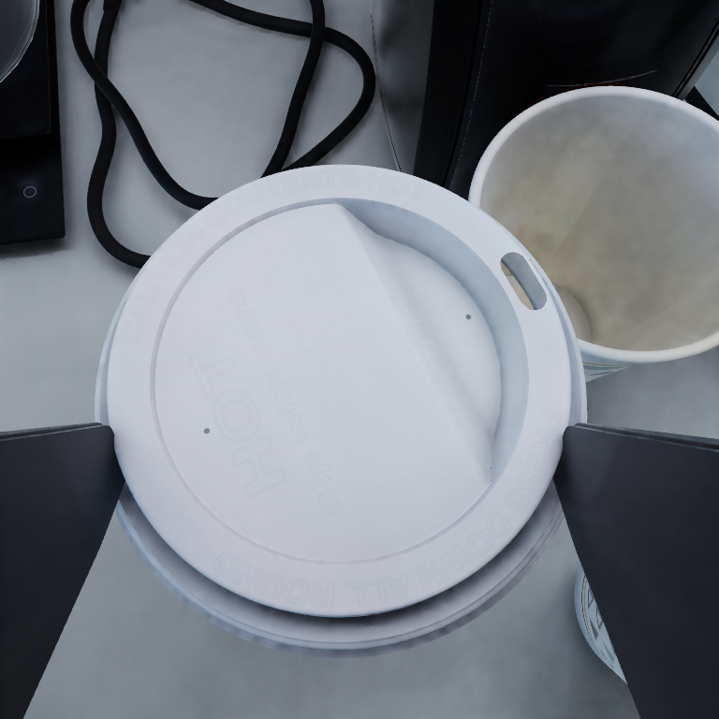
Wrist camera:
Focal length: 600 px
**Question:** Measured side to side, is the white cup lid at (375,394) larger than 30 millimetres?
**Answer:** yes

